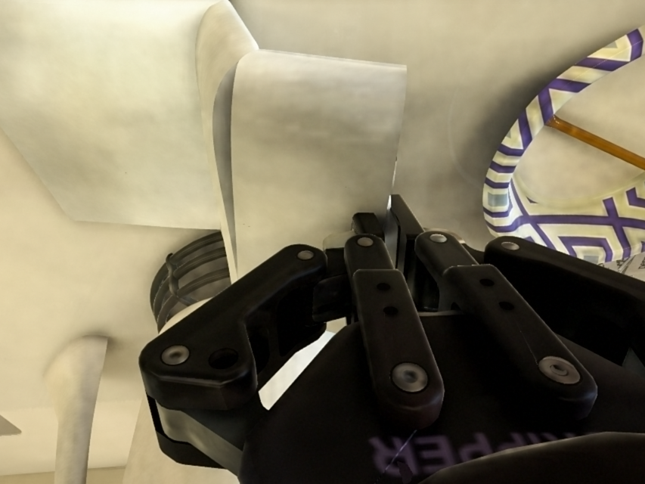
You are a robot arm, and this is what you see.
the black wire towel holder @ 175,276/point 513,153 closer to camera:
point 513,153
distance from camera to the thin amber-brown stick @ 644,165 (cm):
23.8
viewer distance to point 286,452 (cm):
6.8
